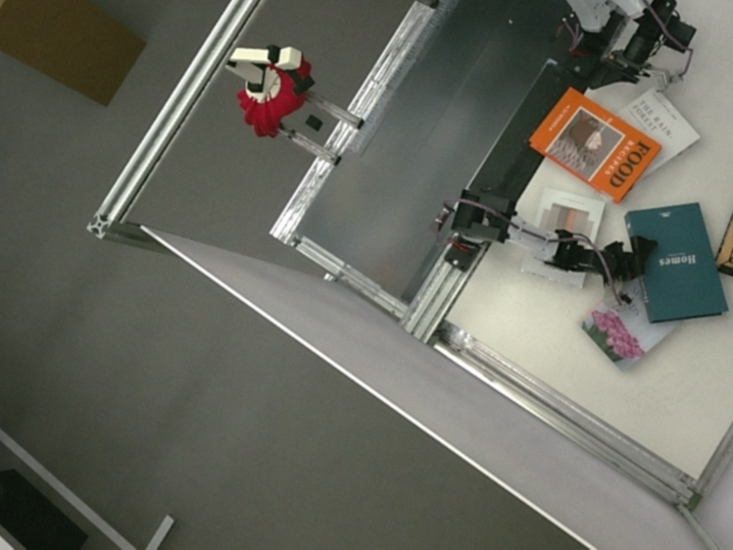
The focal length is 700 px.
In this image, the depth of the orange book located at (608, 150) is roughly 1.74 m.
In this image, the depth of the dark teal book located at (667, 282) is roughly 1.65 m.
The longest visible dimension of the orange book located at (608, 150) is 0.27 m.
The real width of the orange book located at (608, 150) is roughly 0.18 m.
